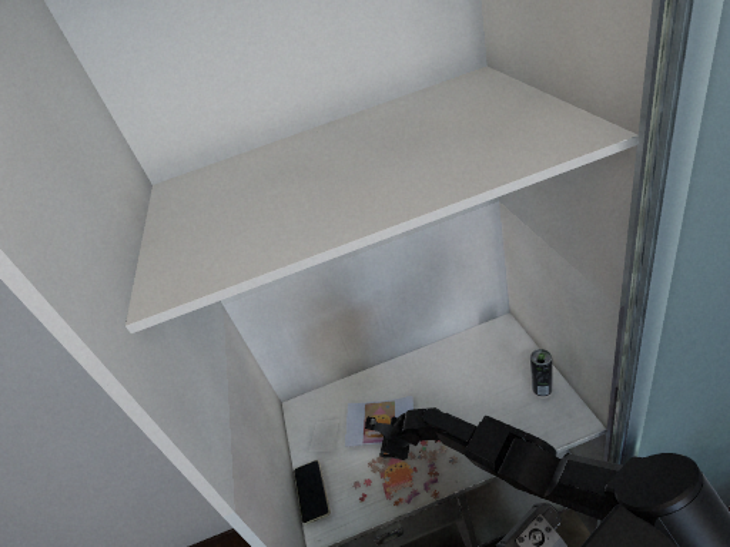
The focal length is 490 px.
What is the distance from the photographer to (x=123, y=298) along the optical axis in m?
0.749

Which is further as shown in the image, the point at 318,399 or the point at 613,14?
the point at 318,399

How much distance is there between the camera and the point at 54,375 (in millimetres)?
1378

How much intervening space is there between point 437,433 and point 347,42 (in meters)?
0.930

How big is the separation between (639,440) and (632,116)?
0.788 m

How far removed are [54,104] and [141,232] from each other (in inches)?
10.21

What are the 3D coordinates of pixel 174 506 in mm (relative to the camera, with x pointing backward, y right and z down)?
(-1846, -720, 882)

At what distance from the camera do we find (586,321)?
1.170m

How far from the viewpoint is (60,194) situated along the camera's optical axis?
676 millimetres

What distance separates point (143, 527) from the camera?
1.867 meters

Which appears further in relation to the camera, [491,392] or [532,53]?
[491,392]

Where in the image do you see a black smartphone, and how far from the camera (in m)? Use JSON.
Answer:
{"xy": [318, 504], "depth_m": 1.308}

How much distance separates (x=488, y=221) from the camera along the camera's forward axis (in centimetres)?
144.3

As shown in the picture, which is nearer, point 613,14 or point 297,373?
point 613,14

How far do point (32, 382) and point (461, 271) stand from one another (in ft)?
4.210

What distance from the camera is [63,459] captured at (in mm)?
1563

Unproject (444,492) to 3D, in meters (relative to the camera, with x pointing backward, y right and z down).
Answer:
(-1.264, 0.205, 0.567)

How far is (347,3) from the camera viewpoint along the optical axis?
102.1 centimetres

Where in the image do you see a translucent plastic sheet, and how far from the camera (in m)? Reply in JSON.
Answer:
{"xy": [328, 439], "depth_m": 1.468}
